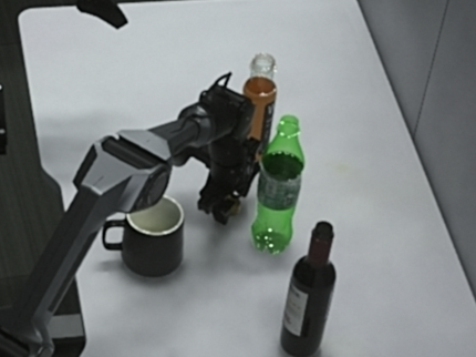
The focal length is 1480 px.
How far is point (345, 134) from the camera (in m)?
2.408
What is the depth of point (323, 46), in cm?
255.3
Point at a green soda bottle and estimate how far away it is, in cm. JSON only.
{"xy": [277, 204], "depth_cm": 213.6}
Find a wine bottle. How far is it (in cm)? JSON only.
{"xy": [299, 336], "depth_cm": 205.4}
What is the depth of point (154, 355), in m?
2.084
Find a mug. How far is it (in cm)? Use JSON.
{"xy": [152, 226], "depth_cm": 221.7}
